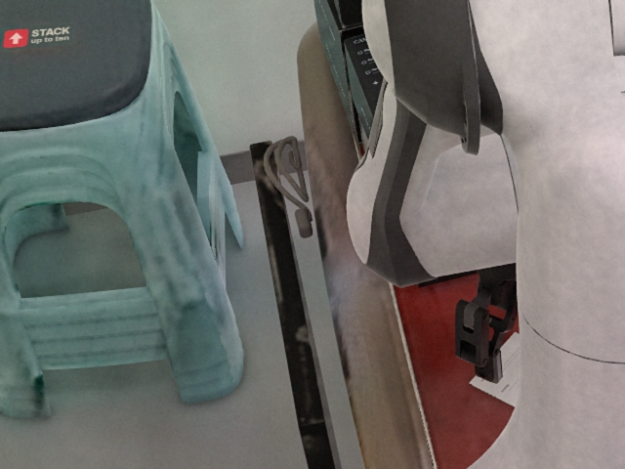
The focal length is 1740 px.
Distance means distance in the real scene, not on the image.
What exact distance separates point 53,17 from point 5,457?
2.167 ft

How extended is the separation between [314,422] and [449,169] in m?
0.503

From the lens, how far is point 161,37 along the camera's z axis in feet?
7.847

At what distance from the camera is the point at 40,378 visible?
2.537 metres

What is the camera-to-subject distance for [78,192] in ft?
7.607

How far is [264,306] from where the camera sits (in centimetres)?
268.8

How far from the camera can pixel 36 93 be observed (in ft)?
7.390

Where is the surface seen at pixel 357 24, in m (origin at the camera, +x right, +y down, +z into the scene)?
(0.043, -0.198, 1.645)

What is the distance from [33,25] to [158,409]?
0.606m

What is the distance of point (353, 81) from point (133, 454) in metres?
1.037

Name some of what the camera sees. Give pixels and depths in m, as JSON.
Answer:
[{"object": "cable", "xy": [304, 225], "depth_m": 1.788}]

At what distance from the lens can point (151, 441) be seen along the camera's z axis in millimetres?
2534

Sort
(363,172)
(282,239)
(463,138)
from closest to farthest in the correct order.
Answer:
(463,138) < (363,172) < (282,239)

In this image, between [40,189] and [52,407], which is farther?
[52,407]

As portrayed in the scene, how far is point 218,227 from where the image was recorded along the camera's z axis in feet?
8.472

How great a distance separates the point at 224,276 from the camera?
2586 millimetres

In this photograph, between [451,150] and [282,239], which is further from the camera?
[282,239]

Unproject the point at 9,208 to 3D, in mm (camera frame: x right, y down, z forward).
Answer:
(-408, -35, 2334)
